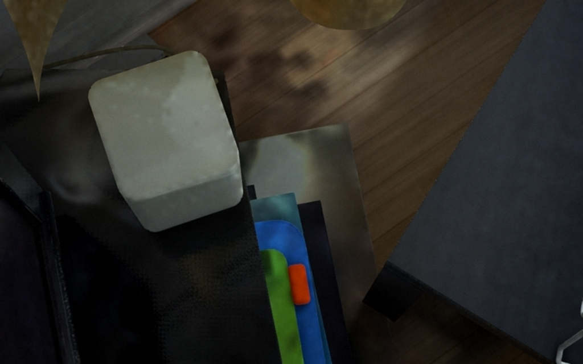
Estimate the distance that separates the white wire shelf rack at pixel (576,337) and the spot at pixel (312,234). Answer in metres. The straight-line distance between the white wire shelf rack at pixel (576,337) and the spot at pixel (312,234) is 0.54 metres.
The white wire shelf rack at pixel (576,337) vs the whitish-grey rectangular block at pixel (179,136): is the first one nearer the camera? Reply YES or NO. NO.
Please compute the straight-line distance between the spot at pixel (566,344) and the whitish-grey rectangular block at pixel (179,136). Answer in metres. A straight line from the spot at pixel (566,344) to the whitish-grey rectangular block at pixel (179,136) would be 0.45 metres long.
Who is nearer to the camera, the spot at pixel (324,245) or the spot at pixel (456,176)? Between the spot at pixel (456,176) and the spot at pixel (324,245), the nearer to the camera turns out to be the spot at pixel (456,176).
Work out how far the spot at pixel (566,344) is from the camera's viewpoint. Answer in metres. From the lens, the spot at pixel (566,344) is about 1.33 metres away.
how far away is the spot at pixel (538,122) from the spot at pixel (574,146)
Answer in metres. The distance separating the spot at pixel (574,146) and the spot at pixel (538,122) is roughly 0.04 metres.
